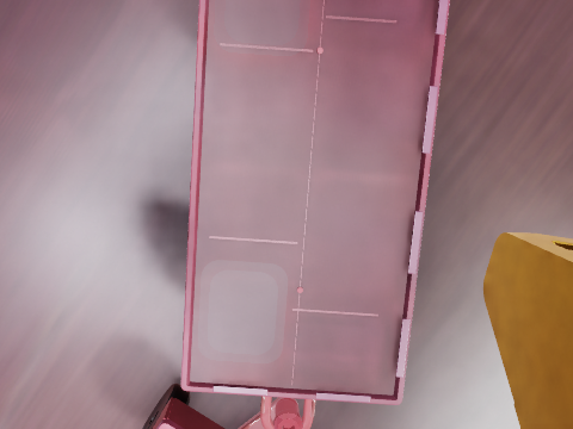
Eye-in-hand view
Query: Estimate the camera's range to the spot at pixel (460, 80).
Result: ~191 mm
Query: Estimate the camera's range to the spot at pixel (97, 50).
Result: ~182 mm
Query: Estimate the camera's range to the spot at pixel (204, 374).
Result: ~158 mm
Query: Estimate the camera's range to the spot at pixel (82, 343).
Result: ~199 mm
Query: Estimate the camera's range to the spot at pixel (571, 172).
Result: ~198 mm
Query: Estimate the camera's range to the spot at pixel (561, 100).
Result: ~194 mm
